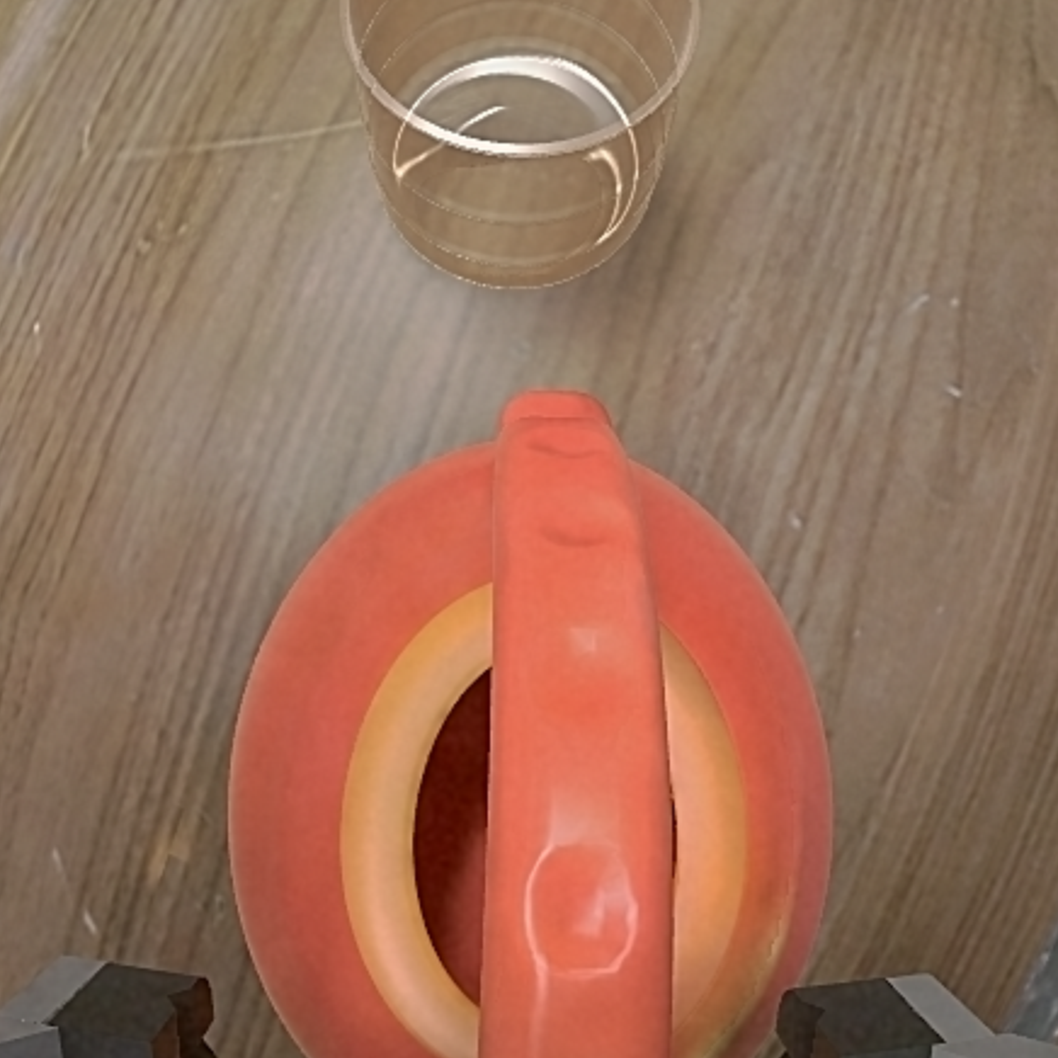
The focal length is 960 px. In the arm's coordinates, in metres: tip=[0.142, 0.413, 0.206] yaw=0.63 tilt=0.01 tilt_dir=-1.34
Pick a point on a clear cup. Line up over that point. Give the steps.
Clear cup: pixel (491, 132)
Spot straight below the gripper: (498, 767)
Error right in the picture ≈ -0.005 m
Error up in the picture ≈ 0.146 m
Picture right, in the arm's axes = (cos(yaw), sin(yaw)) = (cos(0.63), sin(0.63)) = (0.808, 0.589)
Picture up, in the arm's axes = (-sin(yaw), cos(yaw)) = (-0.589, 0.808)
Move = error right · picture right + error up · picture up = -0.005 · (0.808, 0.589) + 0.146 · (-0.589, 0.808) = (-0.090, 0.115) m
New position = tip + move = (0.142, 0.413) + (-0.090, 0.115) = (0.052, 0.528) m
Length of the move = √((-0.090)² + 0.115²) = 0.146 m
Already lined up (within 0.02 m)? 0.146 ≥ 0.02, so no
